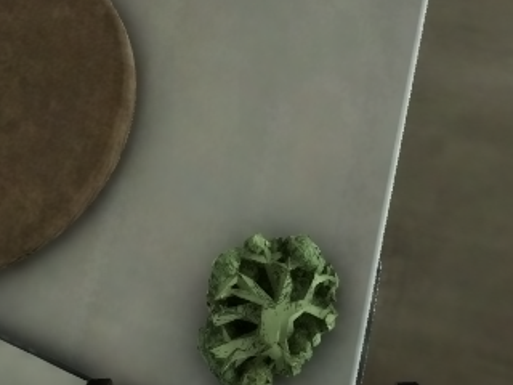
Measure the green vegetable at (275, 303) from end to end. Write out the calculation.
True size ≈ 6.4 cm
Opposite edges: (199, 349), (333, 269)
Size in the image = √((333 - 199)² + (349 - 269)²) = 156 px
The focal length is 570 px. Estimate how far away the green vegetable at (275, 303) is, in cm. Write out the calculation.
Distance = focal length × true size / size in the image = 570 × 6.4 / 156 = 23.4 cm
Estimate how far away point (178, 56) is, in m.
0.29
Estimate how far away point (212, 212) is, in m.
0.27
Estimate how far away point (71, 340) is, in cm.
25.9
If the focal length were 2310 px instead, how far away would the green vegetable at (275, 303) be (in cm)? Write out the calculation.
Distance = focal length × true size / size in the image = 2310 × 6.4 / 156 = 94.8 cm
